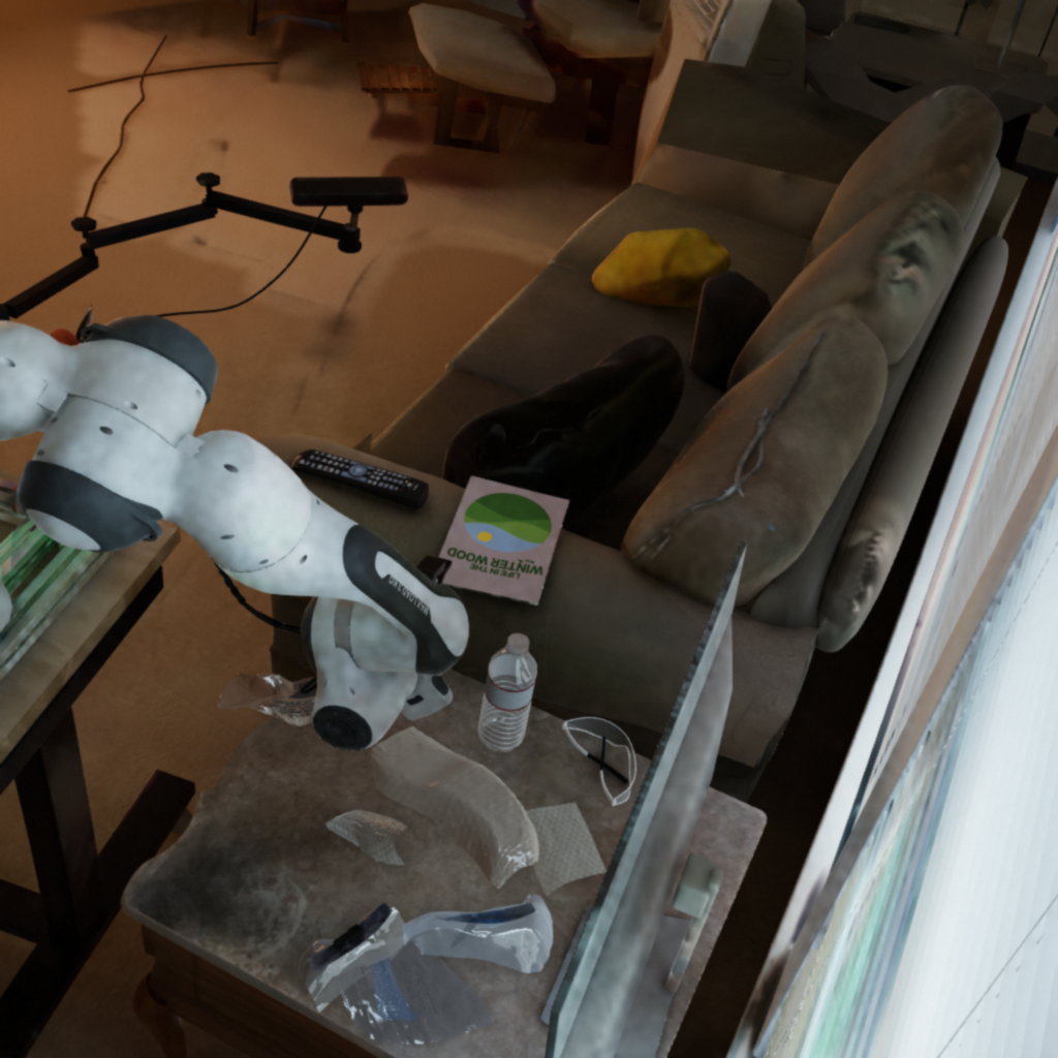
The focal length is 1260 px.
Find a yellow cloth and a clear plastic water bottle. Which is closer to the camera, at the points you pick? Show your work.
Yellow cloth: pixel (654, 271), depth ≈ 276.8 cm
Clear plastic water bottle: pixel (514, 687), depth ≈ 161.8 cm
Comparison: 161.8 < 276.8
Closer to the camera: clear plastic water bottle
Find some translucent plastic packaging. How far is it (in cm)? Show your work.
Location: (443, 783)
Edge pixels: (438, 824), (485, 766)
Size in the image = √((485 − 438)² + (824 − 766)²) = 75 px
Actual size ≈ 9.4 cm
Distance from the camera = focal length × actual size / size in the image = 1260 × 9.4 / 75 = 157.9 cm
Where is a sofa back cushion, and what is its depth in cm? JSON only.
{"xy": [764, 446], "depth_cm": 179.8}
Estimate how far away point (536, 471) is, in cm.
194.7
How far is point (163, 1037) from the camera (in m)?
1.73
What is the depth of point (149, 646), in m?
2.49
